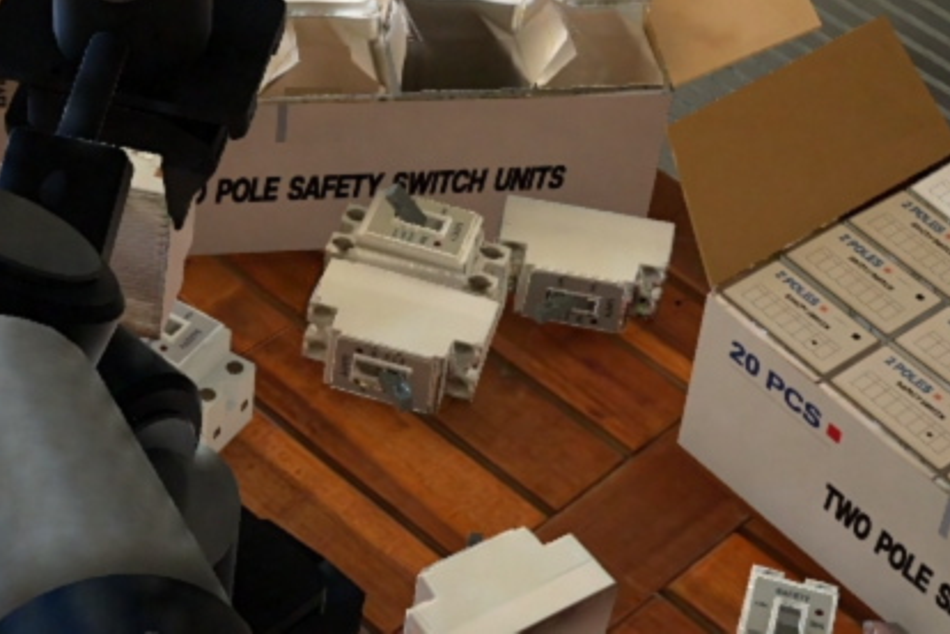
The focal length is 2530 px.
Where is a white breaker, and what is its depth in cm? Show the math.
Location: (446, 253)
Endpoints: (342, 220), (506, 280)
Apparent span = √((506 − 342)² + (280 − 220)²) = 175 px
Actual span ≈ 8.0 cm
Distance = focal length × actual span ÷ apparent span = 2530 × 8.0 ÷ 175 = 115.7 cm
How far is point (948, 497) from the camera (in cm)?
98.9
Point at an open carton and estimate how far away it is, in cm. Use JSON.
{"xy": [604, 53], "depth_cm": 120.2}
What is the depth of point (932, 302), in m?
1.072
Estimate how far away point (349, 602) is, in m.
0.764
